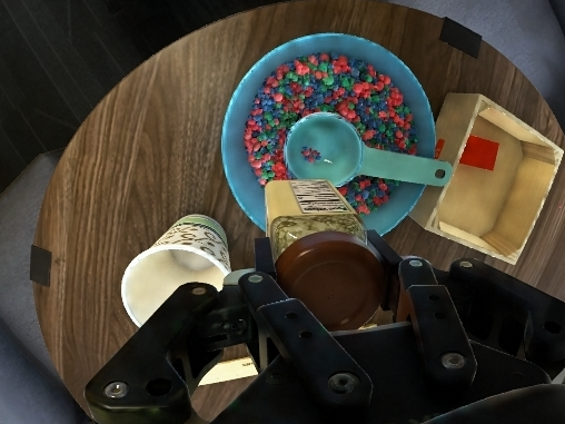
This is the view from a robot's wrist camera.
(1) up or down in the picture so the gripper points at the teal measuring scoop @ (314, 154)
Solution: up
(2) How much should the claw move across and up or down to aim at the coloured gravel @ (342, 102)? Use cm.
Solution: right 5.0; up 6.5
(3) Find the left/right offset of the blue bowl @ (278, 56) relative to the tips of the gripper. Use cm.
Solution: left 0.4
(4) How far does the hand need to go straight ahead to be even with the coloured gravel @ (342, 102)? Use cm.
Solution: 14.6
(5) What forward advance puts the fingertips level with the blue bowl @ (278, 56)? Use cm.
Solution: 13.1
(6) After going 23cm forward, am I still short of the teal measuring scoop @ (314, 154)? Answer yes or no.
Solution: No
